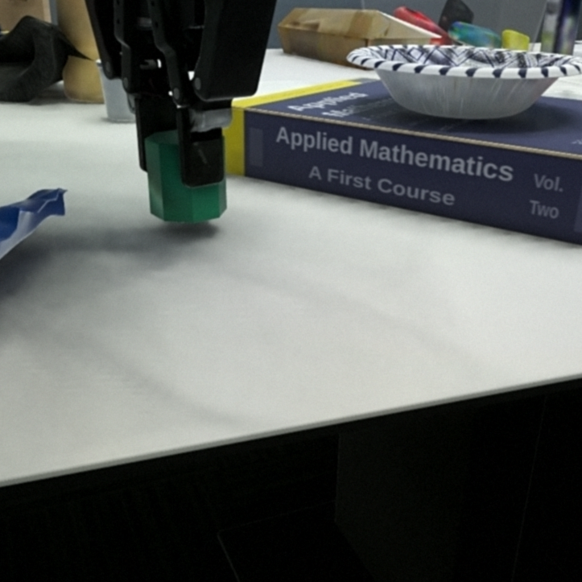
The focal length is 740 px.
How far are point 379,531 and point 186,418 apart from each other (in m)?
0.98

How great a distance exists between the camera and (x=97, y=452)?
207 mm

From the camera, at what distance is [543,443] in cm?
155.0

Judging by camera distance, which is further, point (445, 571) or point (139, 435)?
point (445, 571)

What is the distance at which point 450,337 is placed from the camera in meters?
0.28

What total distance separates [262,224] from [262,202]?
42 millimetres

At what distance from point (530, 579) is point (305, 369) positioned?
1092 mm

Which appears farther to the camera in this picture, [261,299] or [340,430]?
[261,299]

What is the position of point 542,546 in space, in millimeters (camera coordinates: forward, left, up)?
(1269, -437, -444)

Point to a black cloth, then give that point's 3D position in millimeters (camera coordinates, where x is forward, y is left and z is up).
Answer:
(39, 60), at (708, 241, 220)

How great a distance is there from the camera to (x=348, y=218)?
411 millimetres

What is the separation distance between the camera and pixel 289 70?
102.5 cm

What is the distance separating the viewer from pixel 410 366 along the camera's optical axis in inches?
10.07

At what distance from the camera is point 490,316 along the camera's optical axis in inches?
11.60

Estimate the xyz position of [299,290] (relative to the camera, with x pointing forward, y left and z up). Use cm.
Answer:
(31.6, -0.4, 0.0)

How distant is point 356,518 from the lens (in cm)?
120.5

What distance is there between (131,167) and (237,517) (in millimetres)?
955

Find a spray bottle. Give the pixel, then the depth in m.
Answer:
(558, 22), 1.042 m

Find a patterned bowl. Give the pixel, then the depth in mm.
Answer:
(512, 88), 418 mm

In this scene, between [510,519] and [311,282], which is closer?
[311,282]
